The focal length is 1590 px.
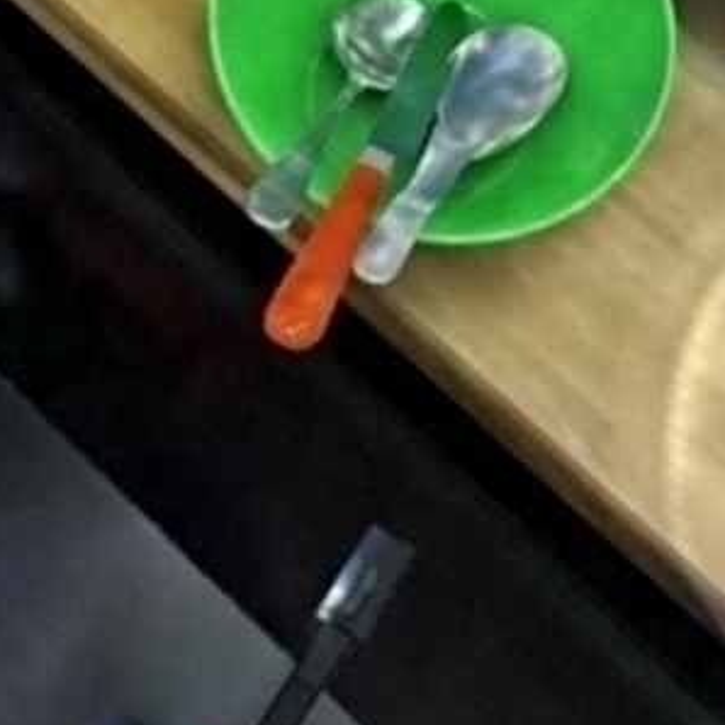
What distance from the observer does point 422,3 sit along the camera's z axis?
0.597 metres

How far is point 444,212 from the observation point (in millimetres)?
573

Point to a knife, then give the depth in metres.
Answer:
(329, 244), 0.477 metres

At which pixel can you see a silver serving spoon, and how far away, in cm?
(502,81), 58.8 cm

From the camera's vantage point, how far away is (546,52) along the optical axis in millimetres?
588

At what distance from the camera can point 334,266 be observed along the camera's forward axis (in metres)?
0.471

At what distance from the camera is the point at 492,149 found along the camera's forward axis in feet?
1.815

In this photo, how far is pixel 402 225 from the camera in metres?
0.502

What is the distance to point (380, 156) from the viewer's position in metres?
0.515

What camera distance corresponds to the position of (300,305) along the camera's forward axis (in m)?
0.455
